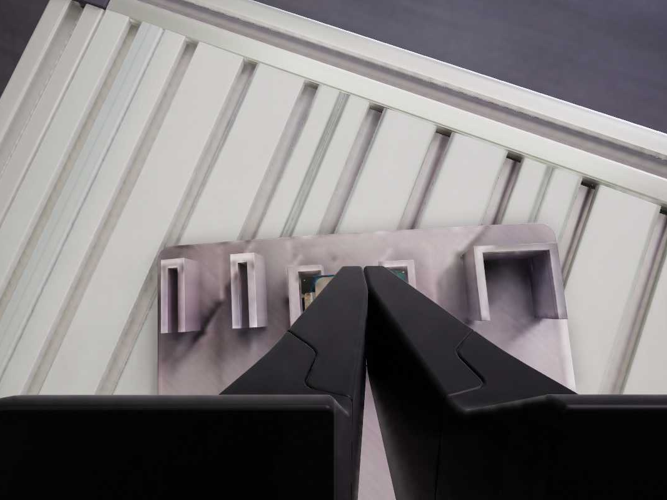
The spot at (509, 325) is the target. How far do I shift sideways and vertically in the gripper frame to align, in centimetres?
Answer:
8.6 right; 9.6 down
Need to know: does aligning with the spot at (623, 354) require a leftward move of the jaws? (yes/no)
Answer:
no
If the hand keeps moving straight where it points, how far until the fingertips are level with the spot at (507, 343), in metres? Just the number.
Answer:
0.130
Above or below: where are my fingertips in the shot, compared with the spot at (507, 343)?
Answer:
above
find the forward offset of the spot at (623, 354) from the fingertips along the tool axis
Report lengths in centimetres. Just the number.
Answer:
13.6
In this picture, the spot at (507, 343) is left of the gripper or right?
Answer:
right
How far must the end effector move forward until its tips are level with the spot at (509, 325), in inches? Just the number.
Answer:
5.3
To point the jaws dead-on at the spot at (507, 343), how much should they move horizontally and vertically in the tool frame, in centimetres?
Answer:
8.5 right; 10.3 down
